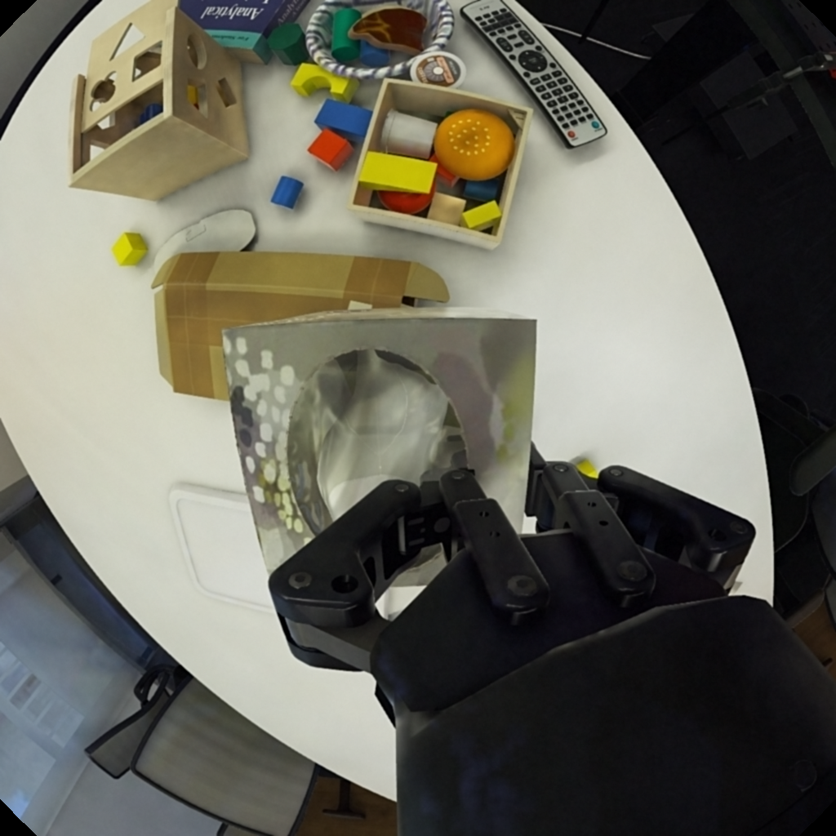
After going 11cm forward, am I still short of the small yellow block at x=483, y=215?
Yes.
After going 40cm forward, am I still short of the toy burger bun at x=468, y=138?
No.
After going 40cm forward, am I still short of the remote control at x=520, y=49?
No.
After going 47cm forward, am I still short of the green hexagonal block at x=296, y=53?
No.
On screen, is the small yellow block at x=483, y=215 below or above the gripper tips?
Above.
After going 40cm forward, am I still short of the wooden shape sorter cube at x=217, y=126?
No.
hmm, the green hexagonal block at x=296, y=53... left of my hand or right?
Left.
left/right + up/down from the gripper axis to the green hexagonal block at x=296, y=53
Left: 14.8cm; up: 34.4cm.
